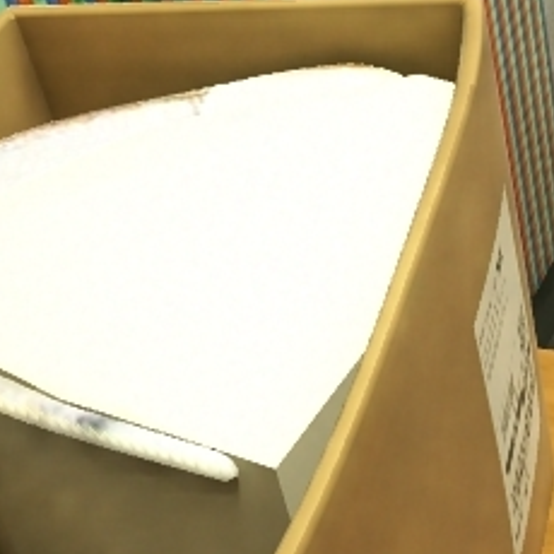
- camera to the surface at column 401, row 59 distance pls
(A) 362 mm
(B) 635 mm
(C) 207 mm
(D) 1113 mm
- B
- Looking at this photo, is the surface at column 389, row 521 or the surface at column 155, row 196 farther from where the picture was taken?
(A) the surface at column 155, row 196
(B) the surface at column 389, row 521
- A
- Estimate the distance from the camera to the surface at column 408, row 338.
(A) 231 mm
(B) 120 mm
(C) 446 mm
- C
